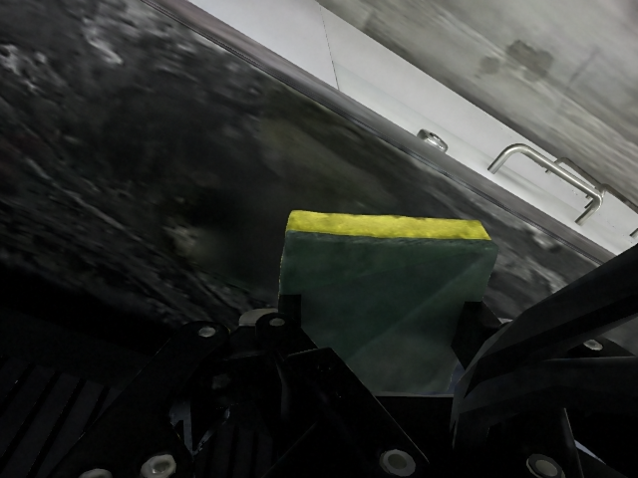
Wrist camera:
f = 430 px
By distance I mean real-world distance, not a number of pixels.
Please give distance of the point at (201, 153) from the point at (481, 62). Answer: About 99.3 centimetres
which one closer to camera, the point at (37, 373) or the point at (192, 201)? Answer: The point at (37, 373)
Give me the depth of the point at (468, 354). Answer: About 14.4 centimetres
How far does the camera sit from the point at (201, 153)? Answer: About 19.8 centimetres
